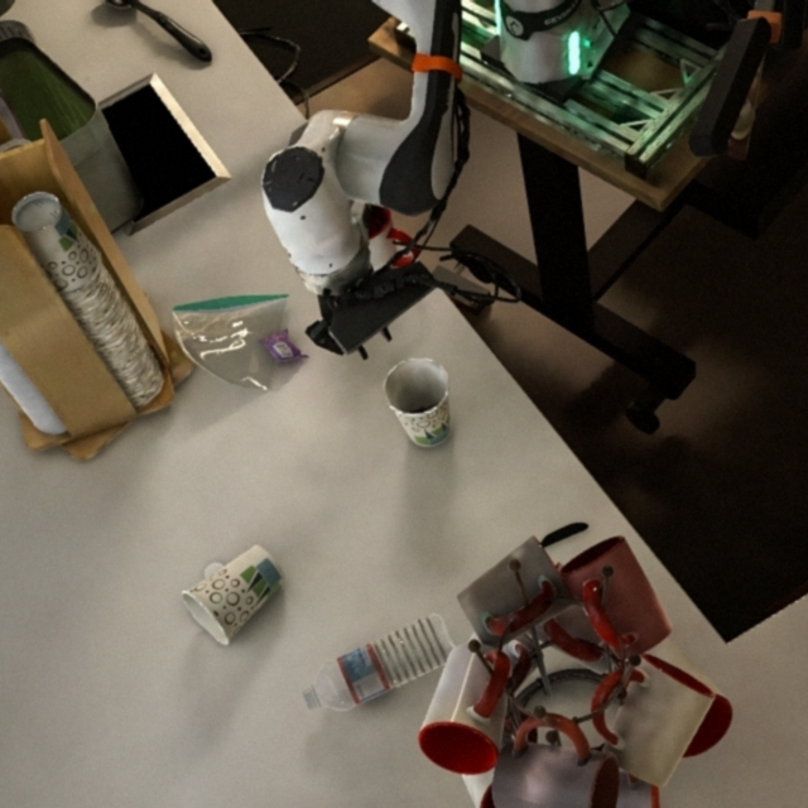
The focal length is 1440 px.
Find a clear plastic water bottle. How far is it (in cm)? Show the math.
Location: (395, 653)
Edge pixels: (305, 700), (449, 634)
Apparent size = √((449 − 305)² + (700 − 634)²) = 158 px
Real size ≈ 19.3 cm
Depth = focal length × real size ÷ apparent size = 1440 × 19.3 ÷ 158 = 175.9 cm
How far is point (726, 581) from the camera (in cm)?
271.5
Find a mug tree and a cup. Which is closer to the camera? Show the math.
Mug tree: at (580, 610), depth ≈ 162.1 cm
Cup: at (227, 595), depth ≈ 181.2 cm
Comparison: 162.1 < 181.2
Closer: mug tree
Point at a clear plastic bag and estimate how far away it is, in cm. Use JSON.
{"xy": [220, 338], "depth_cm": 205.6}
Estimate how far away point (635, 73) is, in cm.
229.2
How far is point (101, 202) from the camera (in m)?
2.18
